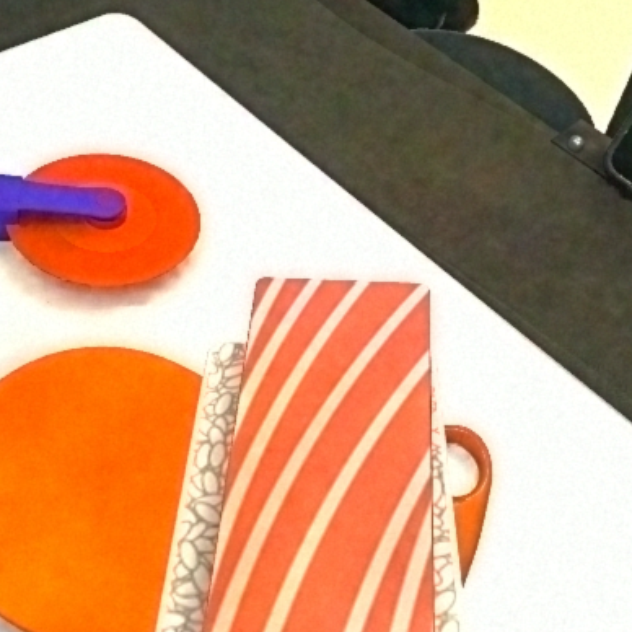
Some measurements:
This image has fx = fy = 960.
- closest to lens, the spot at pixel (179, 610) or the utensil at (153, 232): the spot at pixel (179, 610)
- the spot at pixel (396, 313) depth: 13 cm
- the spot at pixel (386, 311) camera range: 13 cm
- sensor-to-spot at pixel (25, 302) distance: 28 cm
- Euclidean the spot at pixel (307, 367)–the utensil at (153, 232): 19 cm
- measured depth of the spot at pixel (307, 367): 12 cm
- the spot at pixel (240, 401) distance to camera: 12 cm
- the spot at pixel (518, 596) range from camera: 25 cm
